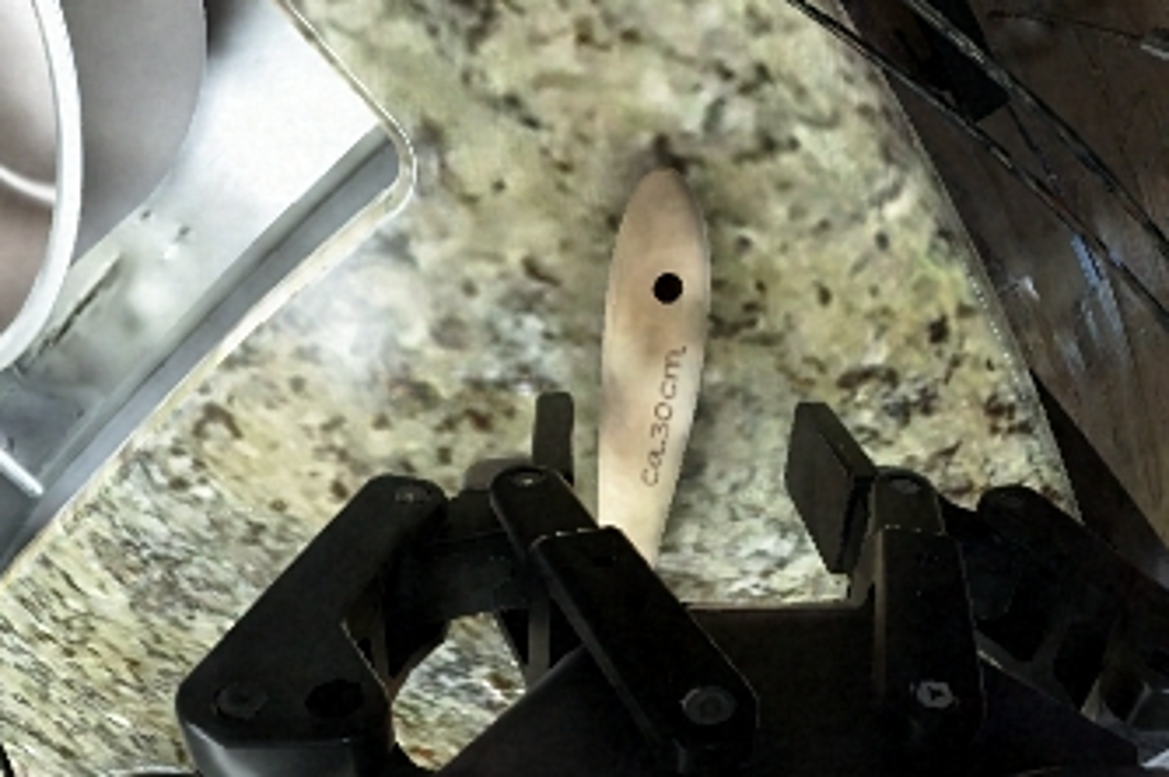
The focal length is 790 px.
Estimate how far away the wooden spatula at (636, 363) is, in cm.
17.1
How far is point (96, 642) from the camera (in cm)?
25.6
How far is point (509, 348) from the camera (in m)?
0.191
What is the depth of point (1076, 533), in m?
0.110
